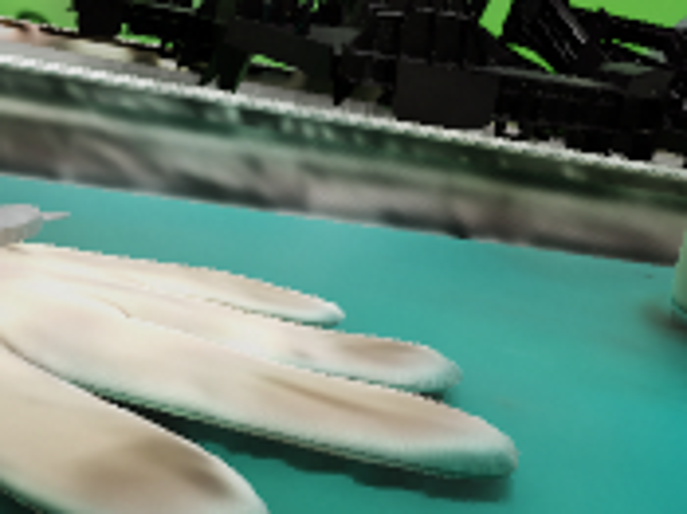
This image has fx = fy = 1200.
point <531, 402> or point <111, 166> in front	point <531, 402>
camera proximity point <563, 29> vs point <186, 151>	point <186, 151>
point <213, 162> range from camera	41.6 cm
